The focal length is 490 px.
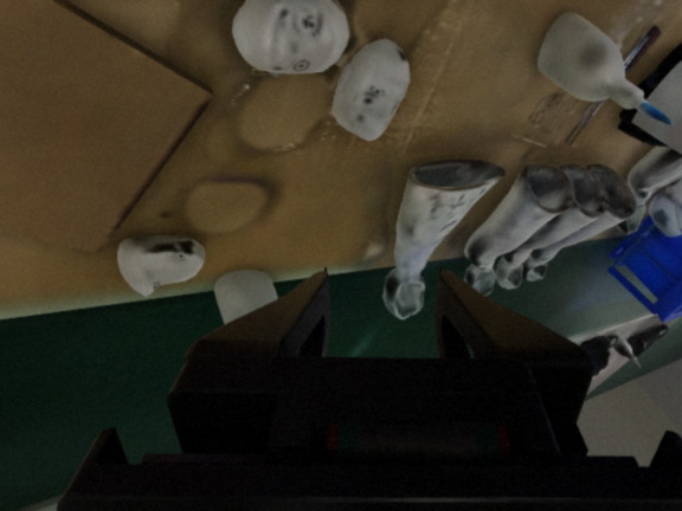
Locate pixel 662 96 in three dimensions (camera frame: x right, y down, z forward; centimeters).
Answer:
(27.9, -13.8, 40.6)

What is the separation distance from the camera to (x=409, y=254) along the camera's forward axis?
1.474ft

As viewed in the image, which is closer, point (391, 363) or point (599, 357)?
point (391, 363)

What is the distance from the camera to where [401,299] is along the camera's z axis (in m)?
0.486

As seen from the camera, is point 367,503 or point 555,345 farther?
point 555,345

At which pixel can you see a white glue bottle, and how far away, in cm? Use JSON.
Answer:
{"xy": [567, 63], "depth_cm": 33.8}

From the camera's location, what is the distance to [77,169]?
10.74 inches

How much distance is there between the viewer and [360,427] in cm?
8.0

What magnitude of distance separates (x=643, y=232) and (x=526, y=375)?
29.90 inches

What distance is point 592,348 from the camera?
119.4 centimetres

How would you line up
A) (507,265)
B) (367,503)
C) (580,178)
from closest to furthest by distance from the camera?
(367,503), (580,178), (507,265)

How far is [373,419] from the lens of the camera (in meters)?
0.080

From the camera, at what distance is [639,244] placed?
0.716 metres

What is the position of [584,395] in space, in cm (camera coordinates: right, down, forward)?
(5.0, 2.9, 9.6)

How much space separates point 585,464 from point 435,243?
359mm

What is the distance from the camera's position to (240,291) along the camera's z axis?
39.1 cm

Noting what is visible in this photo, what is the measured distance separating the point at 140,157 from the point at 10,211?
7.3cm
